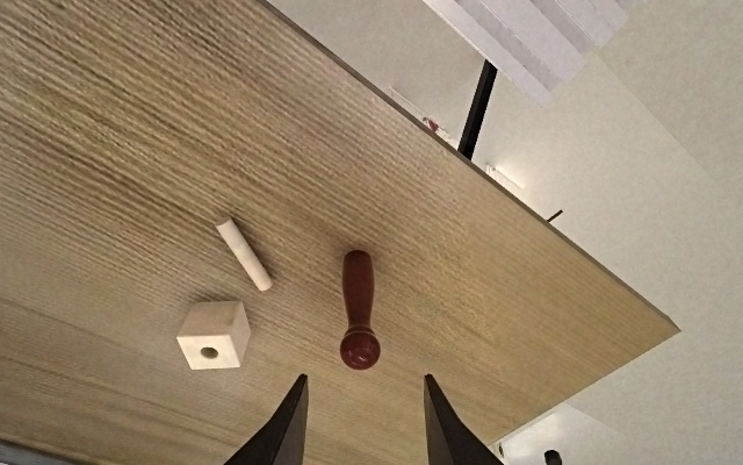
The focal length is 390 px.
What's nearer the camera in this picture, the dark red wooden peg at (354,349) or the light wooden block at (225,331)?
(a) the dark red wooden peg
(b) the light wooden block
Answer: a
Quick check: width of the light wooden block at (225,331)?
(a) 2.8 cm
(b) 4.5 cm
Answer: b
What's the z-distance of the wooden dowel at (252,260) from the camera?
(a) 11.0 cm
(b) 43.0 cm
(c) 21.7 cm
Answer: c
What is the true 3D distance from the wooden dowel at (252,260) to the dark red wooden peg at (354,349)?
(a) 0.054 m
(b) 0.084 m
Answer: b
